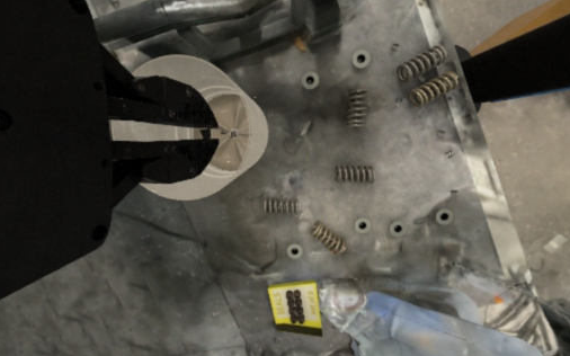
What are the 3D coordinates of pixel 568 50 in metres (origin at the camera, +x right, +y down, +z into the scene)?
(0.581, -0.271, 0.440)

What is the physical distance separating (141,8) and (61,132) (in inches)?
8.39

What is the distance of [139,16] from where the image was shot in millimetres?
180

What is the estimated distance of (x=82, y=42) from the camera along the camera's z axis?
55 millimetres

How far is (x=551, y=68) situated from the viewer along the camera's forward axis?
1.567 ft

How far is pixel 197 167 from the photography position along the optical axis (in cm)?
14.9

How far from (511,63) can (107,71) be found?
0.843 meters

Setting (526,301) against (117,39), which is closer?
(117,39)

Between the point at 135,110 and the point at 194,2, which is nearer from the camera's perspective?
the point at 135,110

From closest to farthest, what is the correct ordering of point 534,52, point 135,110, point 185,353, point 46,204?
point 46,204 → point 135,110 → point 185,353 → point 534,52

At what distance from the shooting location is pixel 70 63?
5.3cm

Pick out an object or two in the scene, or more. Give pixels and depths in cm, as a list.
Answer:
- long dark grey bar (137, 27): 18.2 cm
- tan coil spring (427, 99): 28.2 cm

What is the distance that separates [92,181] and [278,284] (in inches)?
13.93

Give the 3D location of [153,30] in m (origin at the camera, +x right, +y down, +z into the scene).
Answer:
(-0.131, -0.147, 0.186)

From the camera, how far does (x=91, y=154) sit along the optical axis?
61mm

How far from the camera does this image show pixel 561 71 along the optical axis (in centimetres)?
46.5

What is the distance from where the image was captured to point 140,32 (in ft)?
0.599

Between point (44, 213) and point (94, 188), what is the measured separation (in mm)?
13
